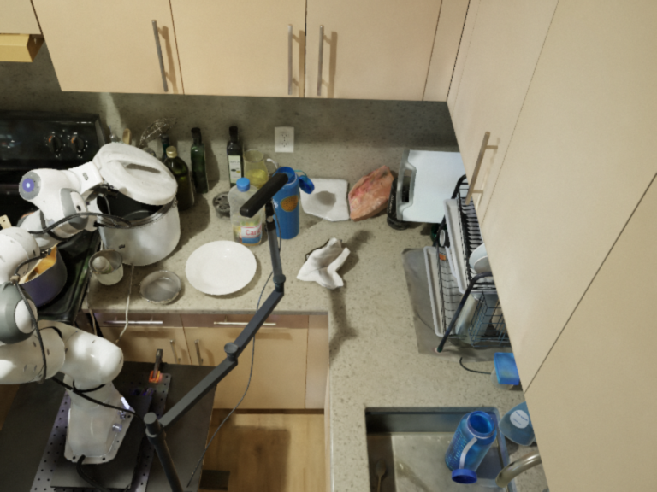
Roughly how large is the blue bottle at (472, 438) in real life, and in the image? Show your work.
Real size: about 20.5 cm
Opposite edges: (454, 481), (484, 412)
Apparent size = sqrt((484 - 454)^2 + (481 - 412)^2) = 75 px
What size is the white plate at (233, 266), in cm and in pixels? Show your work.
Real size: about 23.1 cm
Opposite edges: (185, 267), (256, 267)
Apparent size = 256 - 185 = 71 px
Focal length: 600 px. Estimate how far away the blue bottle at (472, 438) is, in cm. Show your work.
Distance from the camera = focal length * real size / apparent size = 600 * 20.5 / 75 = 164.0 cm
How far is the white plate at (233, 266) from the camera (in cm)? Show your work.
Distance from the camera = focal length * real size / apparent size = 600 * 23.1 / 71 = 195.2 cm
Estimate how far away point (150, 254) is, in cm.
197.8
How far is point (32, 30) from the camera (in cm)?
154.4
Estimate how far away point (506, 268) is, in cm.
122.0
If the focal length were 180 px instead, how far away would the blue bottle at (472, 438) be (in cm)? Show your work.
Distance from the camera = focal length * real size / apparent size = 180 * 20.5 / 75 = 49.2 cm
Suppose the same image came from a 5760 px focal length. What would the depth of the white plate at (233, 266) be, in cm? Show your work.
Distance from the camera = focal length * real size / apparent size = 5760 * 23.1 / 71 = 1874.0 cm
